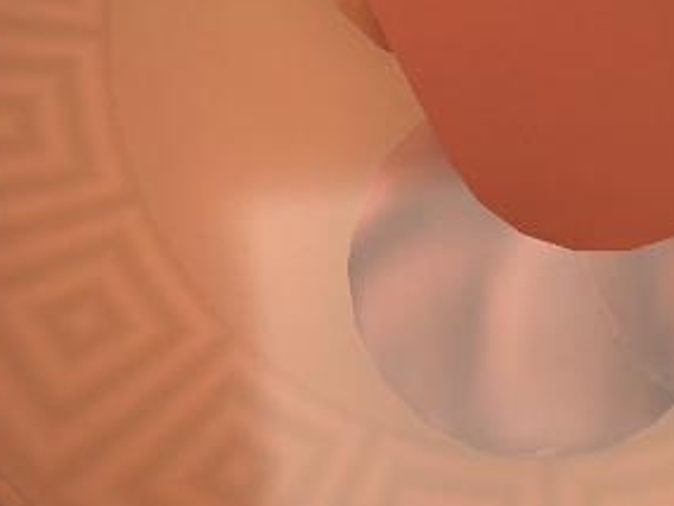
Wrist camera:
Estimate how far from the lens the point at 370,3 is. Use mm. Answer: I'd say 97 millimetres.
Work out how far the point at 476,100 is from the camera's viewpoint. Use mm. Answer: Maybe 96 millimetres.
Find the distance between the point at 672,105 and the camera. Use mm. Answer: Its depth is about 95 millimetres.
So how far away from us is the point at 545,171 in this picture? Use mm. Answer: 95 millimetres from the camera.
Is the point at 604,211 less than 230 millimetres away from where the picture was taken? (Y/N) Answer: Y
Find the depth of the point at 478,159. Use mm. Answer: About 96 millimetres from the camera.
